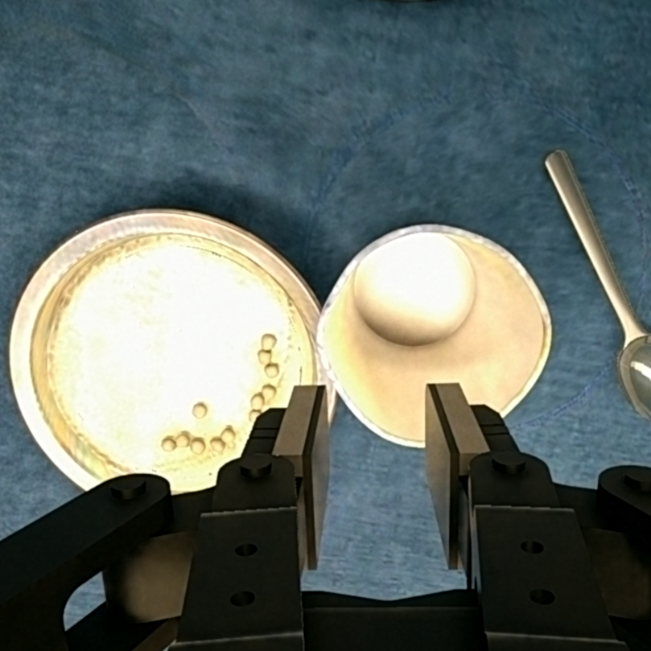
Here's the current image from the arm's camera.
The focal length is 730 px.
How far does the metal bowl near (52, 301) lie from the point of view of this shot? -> about 12.0 in
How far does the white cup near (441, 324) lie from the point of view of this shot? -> about 12.8 in
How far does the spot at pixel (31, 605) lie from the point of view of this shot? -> about 3.4 in
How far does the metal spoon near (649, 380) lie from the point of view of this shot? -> about 13.1 in
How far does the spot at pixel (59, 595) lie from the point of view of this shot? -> about 3.6 in
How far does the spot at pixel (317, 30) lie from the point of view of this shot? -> about 11.8 in
